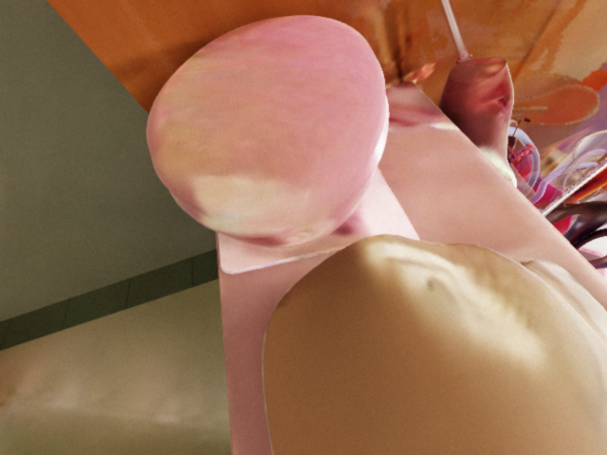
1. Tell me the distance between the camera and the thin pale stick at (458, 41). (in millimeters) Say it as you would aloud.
one hundred thirty-seven millimetres
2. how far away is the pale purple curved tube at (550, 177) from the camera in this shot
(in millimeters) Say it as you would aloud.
two hundred seventy-three millimetres
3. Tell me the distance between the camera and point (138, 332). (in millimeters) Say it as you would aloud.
four hundred thirty-five millimetres
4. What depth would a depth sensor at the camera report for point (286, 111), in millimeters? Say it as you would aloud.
seventy-five millimetres
